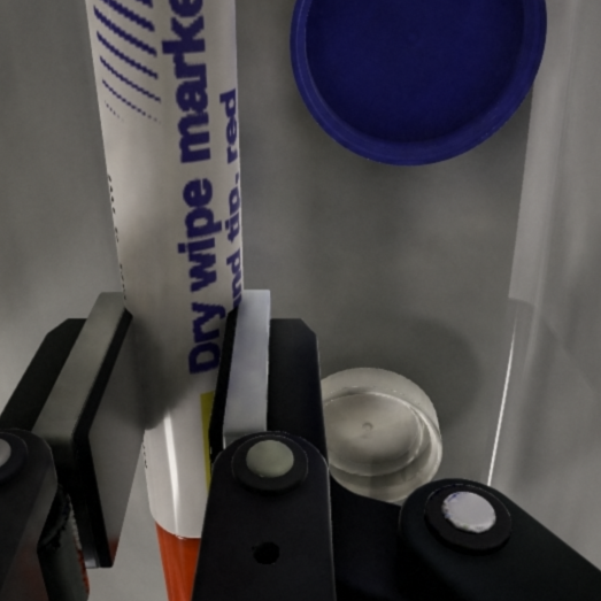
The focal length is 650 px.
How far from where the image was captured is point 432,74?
0.11 m

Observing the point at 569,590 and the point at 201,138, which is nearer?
the point at 569,590

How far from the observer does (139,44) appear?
0.243 feet

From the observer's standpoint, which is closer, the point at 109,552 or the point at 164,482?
the point at 109,552

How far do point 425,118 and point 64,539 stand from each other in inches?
3.52

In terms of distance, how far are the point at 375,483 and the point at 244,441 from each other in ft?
0.32

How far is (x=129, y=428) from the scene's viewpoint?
92mm

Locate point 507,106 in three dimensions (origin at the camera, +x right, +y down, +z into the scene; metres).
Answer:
(0.034, -0.032, 0.107)

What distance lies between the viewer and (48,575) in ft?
0.21

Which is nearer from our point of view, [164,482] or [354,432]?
[164,482]

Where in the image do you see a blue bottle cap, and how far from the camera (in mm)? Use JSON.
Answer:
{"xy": [410, 18], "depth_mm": 109}

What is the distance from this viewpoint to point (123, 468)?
0.09 m

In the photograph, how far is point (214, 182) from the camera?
0.278ft

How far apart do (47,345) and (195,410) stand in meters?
0.02

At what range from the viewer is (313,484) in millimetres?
63

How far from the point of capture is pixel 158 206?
0.274ft

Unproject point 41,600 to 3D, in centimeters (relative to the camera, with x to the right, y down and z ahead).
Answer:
(-2.5, 2.9, 6.2)

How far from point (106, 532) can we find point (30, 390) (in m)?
0.02
